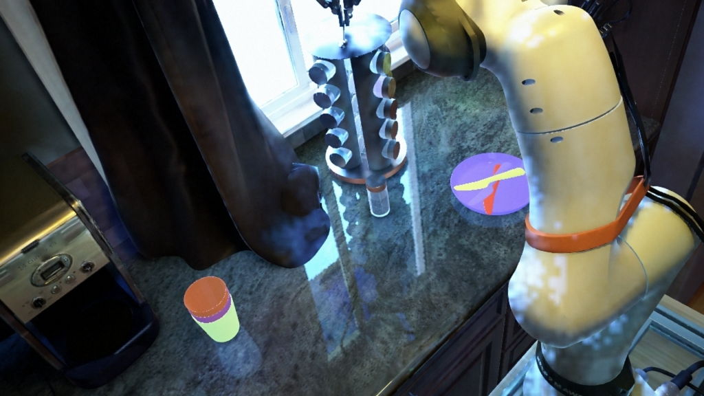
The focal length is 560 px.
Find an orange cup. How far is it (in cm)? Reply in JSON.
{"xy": [205, 296], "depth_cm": 103.1}
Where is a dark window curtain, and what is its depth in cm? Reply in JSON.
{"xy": [174, 172], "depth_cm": 108.6}
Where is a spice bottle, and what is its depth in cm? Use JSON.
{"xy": [379, 201], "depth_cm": 118.0}
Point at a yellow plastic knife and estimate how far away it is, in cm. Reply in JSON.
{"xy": [475, 185], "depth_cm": 119.1}
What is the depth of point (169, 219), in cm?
116.8
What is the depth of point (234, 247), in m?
1.208
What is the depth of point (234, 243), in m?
1.209
